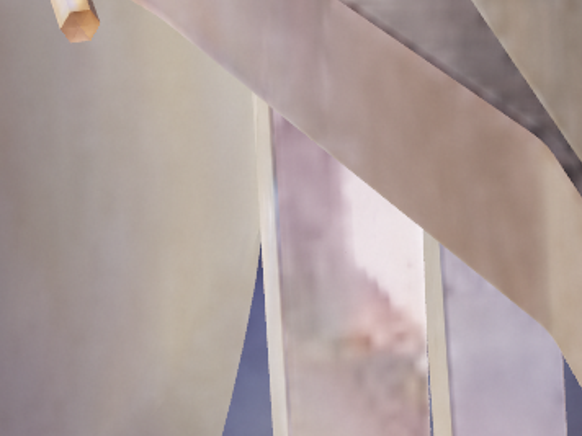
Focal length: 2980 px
[request] Can you measure the surface at (43, 106) to the surface at (113, 373)?
[reply] 154 mm
[request] Could you figure out which of the surface at (183, 13) and the surface at (401, 54) is farther away?
[reply] the surface at (183, 13)
[request] How far is the surface at (280, 93) from where the picture was taken?
[reply] 526 mm
